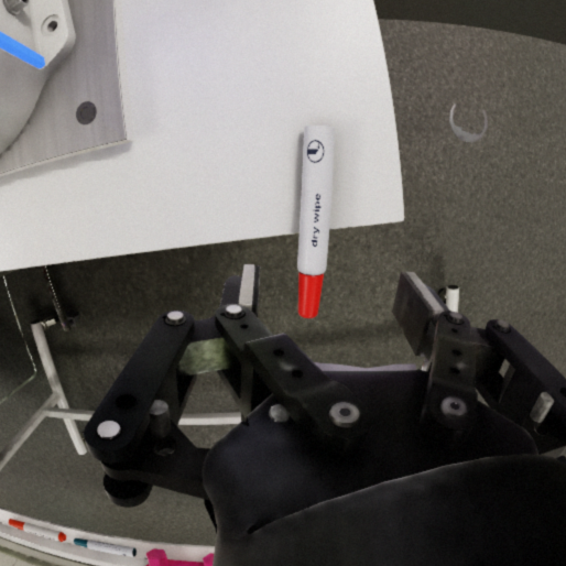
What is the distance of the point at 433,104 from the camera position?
889mm

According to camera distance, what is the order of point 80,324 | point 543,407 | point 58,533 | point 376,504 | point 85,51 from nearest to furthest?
point 376,504
point 543,407
point 85,51
point 58,533
point 80,324

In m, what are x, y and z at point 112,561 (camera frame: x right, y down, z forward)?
(-0.287, 0.512, 0.472)

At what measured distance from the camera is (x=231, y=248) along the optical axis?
3.272 ft

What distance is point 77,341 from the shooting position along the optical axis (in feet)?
3.532

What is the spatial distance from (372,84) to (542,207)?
1.136m

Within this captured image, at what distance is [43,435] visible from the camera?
3.984ft

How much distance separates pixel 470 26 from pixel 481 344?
1167 mm

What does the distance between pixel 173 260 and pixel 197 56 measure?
85.0cm

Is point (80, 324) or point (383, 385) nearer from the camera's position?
point (383, 385)

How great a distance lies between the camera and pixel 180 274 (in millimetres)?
1016

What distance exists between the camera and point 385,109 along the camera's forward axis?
0.695 feet

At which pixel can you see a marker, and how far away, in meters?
(318,155), 0.202 meters

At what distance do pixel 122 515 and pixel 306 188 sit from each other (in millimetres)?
1814

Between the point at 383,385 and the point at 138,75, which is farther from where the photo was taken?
the point at 138,75

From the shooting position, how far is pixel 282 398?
8.2 centimetres

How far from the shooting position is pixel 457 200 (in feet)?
3.205

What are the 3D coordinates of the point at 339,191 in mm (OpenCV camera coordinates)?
(37, -59, 227)
